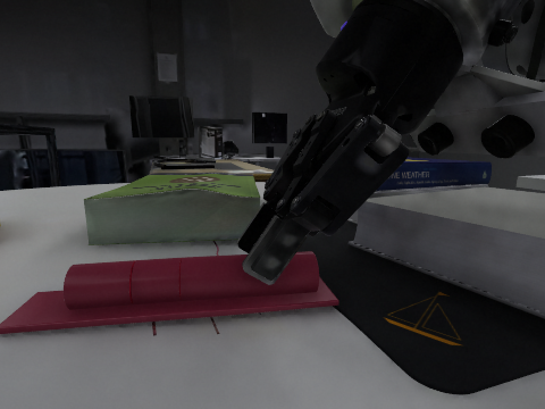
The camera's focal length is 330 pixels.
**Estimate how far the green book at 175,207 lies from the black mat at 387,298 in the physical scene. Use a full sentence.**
From the black mat at 387,298 to the green book at 175,207 it is 21cm.

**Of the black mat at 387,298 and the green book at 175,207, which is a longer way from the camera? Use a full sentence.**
Checking the black mat at 387,298 against the green book at 175,207, the farther from the camera turns out to be the green book.

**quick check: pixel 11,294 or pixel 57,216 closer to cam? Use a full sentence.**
Of pixel 11,294 and pixel 57,216, nearest the camera position is pixel 11,294.

